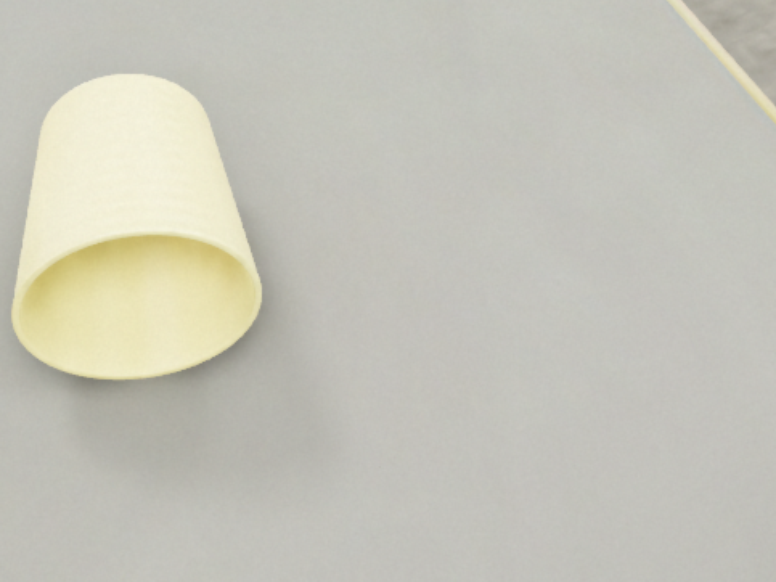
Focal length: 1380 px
Q1. How wide is the yellow cup at (166, 259), for grasping purposes?
A1. 2.8 inches

Q2. Let me know the depth of the yellow cup at (166, 259).
A2. 19.4 inches

Q3. Can you estimate how long the yellow cup at (166, 259) is?
A3. 4.0 inches

